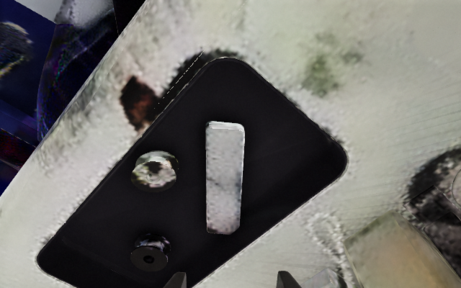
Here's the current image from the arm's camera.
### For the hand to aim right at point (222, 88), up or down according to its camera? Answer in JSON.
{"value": "up"}

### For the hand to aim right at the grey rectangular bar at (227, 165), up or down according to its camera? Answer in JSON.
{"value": "up"}

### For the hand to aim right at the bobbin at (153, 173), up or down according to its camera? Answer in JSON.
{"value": "up"}

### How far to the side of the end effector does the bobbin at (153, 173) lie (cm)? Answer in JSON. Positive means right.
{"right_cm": -3.4}

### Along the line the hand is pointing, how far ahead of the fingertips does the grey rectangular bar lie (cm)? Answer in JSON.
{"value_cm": 4.7}

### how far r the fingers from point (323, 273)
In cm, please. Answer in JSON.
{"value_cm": 6.7}

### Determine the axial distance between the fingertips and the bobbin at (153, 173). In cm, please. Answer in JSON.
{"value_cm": 5.0}

